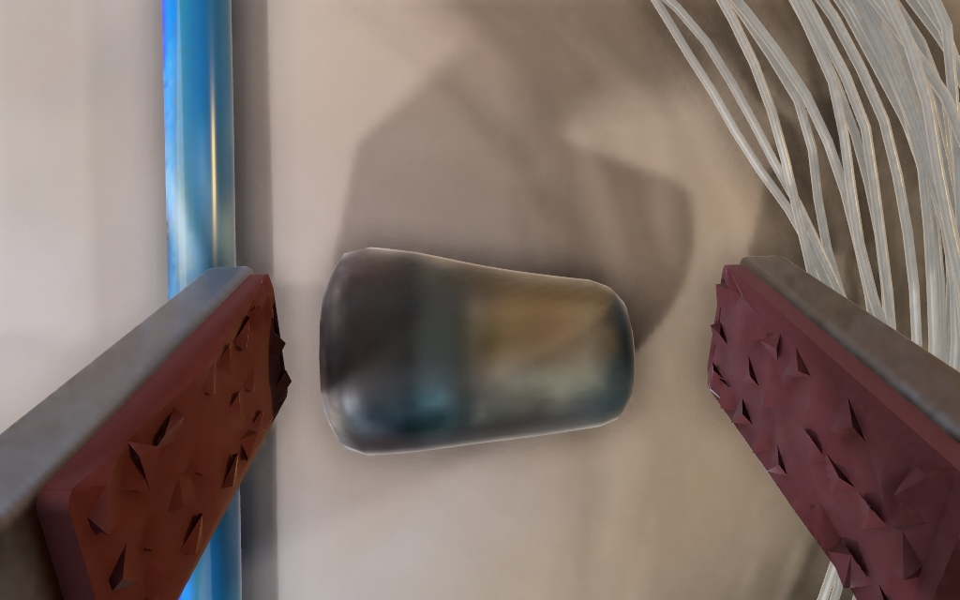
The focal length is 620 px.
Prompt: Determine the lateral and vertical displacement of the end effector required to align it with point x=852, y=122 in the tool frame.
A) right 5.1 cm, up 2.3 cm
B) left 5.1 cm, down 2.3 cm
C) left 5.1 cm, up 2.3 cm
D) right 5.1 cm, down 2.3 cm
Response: A)

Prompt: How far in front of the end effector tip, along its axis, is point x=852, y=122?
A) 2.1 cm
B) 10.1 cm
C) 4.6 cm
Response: A)

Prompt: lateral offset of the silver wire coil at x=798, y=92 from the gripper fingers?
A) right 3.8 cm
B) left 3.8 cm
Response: A)

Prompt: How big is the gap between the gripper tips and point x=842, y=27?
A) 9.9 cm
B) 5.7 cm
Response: B)

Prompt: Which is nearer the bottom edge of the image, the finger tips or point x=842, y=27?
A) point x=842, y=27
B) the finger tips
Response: B)

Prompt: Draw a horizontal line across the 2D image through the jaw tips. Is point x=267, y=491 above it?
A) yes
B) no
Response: B)

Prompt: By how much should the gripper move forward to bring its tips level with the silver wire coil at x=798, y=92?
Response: 1.2 cm.

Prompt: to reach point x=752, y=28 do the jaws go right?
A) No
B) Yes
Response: B)

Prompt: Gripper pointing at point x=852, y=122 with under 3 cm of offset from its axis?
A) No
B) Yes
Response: A)

